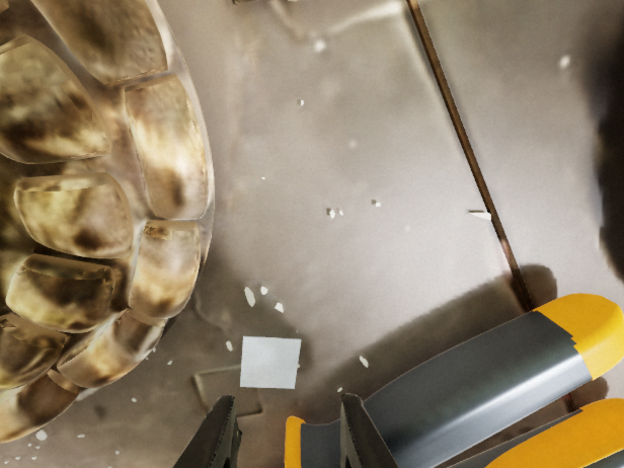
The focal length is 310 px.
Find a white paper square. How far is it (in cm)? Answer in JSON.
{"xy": [279, 370], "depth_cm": 10.7}
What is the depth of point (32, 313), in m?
0.064
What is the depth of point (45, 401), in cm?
7.9
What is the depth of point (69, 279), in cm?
6.5
